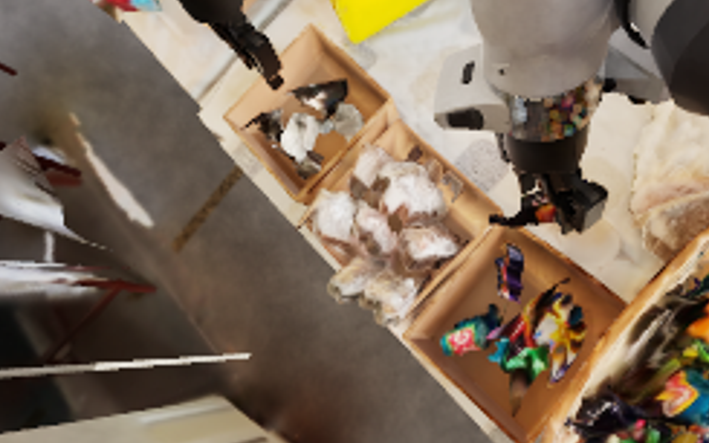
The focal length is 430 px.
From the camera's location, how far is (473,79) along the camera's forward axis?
327 mm

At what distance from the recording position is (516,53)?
0.844 ft

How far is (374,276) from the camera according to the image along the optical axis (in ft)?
2.12

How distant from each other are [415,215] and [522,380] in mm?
284

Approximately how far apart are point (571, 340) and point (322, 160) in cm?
53.2

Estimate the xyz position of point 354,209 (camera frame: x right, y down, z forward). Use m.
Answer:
(0.020, -0.012, 0.673)

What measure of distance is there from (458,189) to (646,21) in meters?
0.43

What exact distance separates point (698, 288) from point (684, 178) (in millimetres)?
176

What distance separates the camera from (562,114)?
0.28 meters

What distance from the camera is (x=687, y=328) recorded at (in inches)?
16.24

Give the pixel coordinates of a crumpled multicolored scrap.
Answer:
(565, 322)

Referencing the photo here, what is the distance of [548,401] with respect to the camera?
0.55 m

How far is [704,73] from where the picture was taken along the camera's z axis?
0.18 m

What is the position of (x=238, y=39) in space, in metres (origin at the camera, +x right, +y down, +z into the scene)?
(-0.122, -0.221, 0.608)

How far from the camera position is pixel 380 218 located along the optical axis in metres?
0.65
